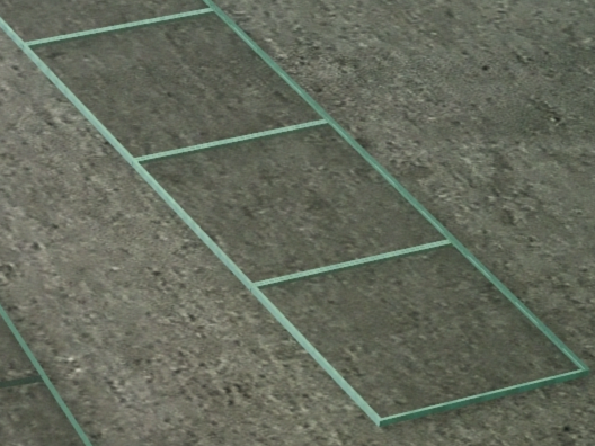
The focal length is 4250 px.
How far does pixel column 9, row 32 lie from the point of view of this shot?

Looks like 1.87 m.

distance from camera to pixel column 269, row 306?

Estimated at 1.71 m.

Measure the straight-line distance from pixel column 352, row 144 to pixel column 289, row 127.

My estimate is 0.03 m.

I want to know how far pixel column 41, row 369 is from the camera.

It's 1.65 m away.

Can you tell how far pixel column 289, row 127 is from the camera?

Somewhere near 1.83 m.

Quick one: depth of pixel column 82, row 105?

Approximately 1.82 m.

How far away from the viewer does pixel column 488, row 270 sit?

That's 1.76 m.

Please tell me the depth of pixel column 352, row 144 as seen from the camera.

Its depth is about 1.83 m.

